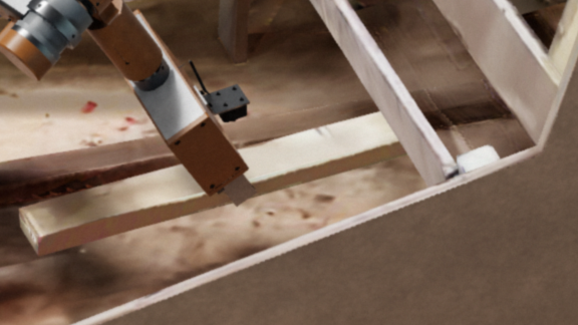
Question: Can you tell if the light wooden slat at (159, 206) is more than 4.3 m away from the camera? (Y/N)
Answer: N

Question: Can you tell if point (444, 166) is more than 0.7 m away from the camera? (Y/N)
Answer: Y

Question: Can you tell if point (481, 24) is more than 0.8 m away from the camera? (Y/N)
Answer: Y

